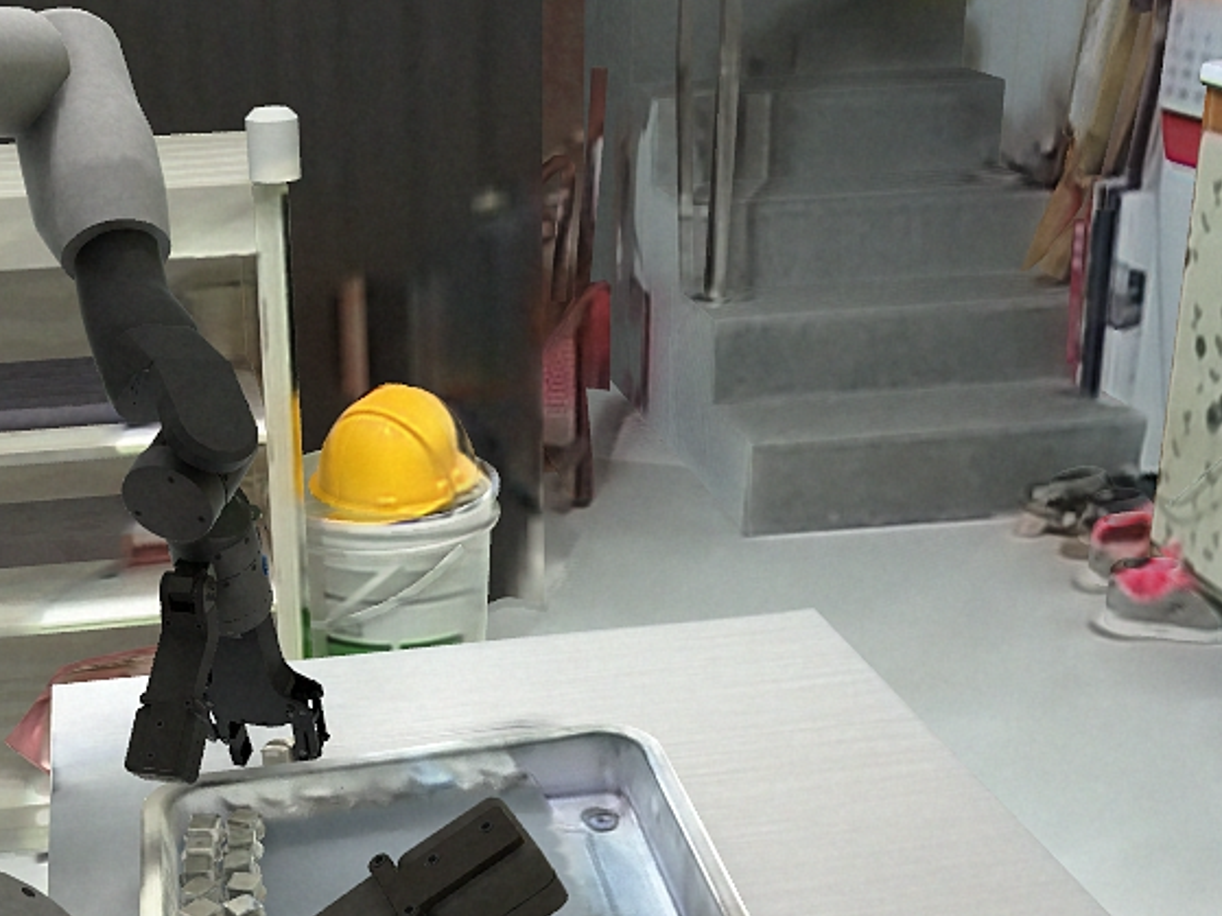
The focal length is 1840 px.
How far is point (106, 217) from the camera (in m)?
1.173
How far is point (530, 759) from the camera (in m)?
1.232
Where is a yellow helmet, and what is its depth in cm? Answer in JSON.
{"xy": [414, 471], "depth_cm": 253.1}
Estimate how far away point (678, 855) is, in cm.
112.1
